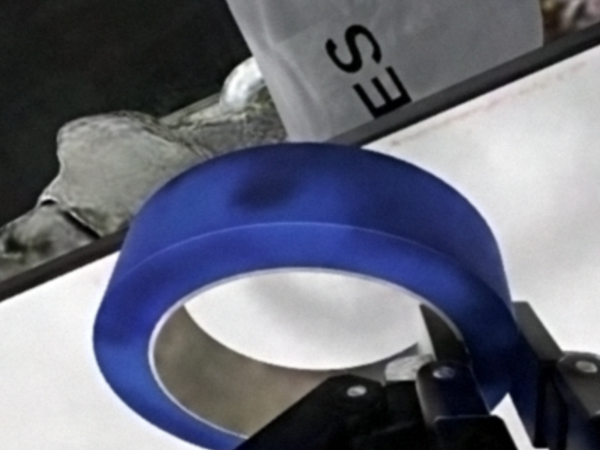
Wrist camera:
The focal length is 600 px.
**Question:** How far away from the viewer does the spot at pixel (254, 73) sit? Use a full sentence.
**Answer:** The spot at pixel (254, 73) appears at a camera distance of 597 mm.

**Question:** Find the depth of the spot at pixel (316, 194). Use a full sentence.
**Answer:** The picture puts the spot at pixel (316, 194) at a depth of 122 mm.

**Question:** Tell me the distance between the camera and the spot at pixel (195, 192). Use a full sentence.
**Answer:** Relative to the camera, the spot at pixel (195, 192) sits at a depth of 132 mm.

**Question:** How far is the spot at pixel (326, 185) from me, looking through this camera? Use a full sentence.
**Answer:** The camera is separated from the spot at pixel (326, 185) by 124 mm.

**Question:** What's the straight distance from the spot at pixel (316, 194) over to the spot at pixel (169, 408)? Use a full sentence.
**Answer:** The distance separating the spot at pixel (316, 194) and the spot at pixel (169, 408) is roughly 81 mm.

